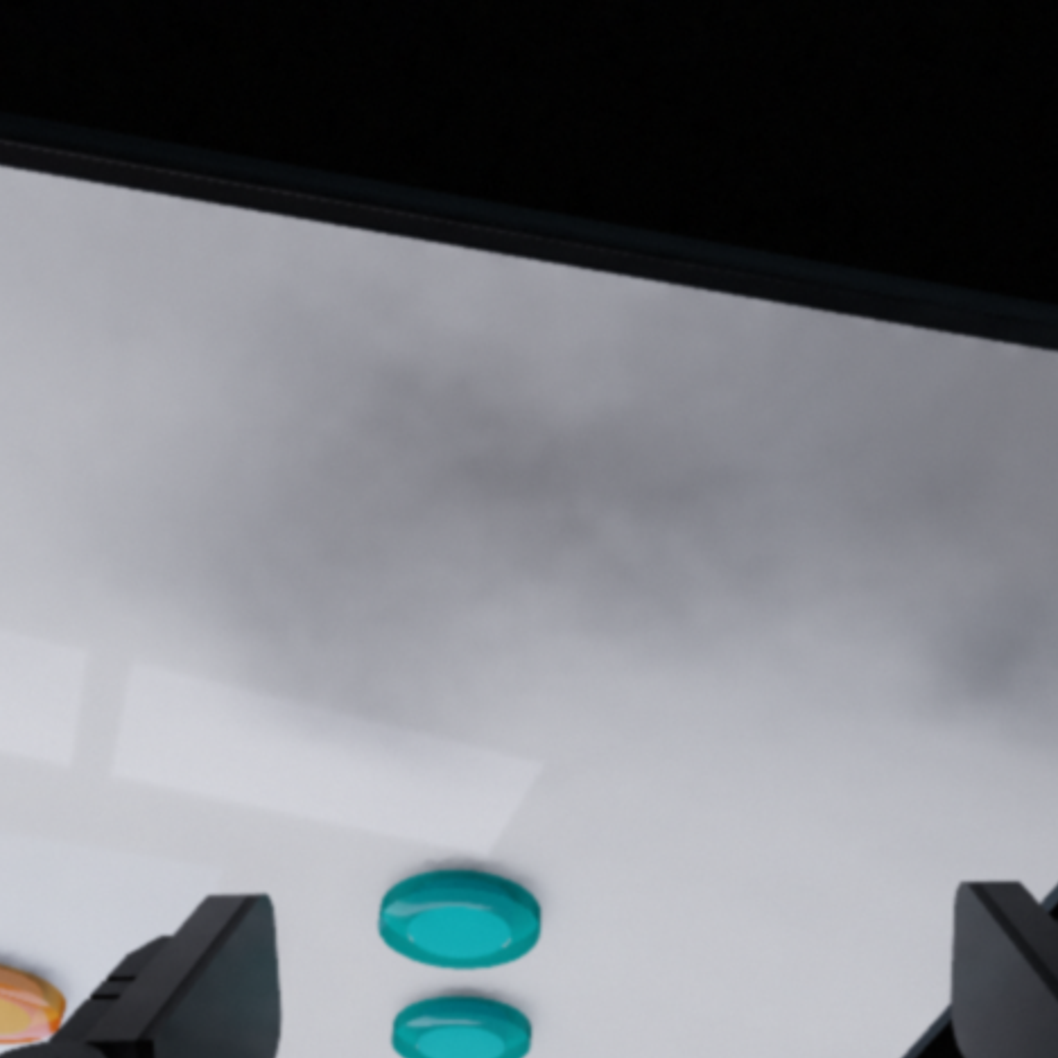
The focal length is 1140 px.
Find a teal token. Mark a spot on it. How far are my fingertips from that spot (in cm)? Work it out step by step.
Where the fingertips would meet: at (616, 938), depth: about 15.0 cm
Teal token: at (480, 1022), depth: about 22.7 cm
Forward = object depth - fingertip depth = 22.7 - 15.0 = 7.7 cm
Right of the fingertips: about -2.8 cm
Down from the fingertips: about 3.8 cm
Distance = sqrt(forward^2 + right^2 + down^2) = sqrt(7.7^2 + (-2.8)^2 + 3.8^2) = 9.0 cm
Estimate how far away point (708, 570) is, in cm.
14.8
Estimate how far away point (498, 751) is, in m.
0.175
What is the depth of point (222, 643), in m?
0.156
